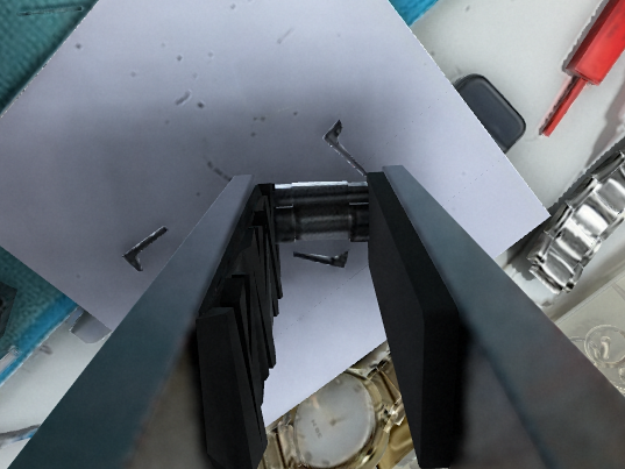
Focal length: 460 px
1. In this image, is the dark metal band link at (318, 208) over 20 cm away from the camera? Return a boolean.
false
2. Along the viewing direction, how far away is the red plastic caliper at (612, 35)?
11.6 cm
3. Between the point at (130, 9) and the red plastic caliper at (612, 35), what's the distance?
11.9 cm
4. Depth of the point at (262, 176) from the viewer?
12.2 cm
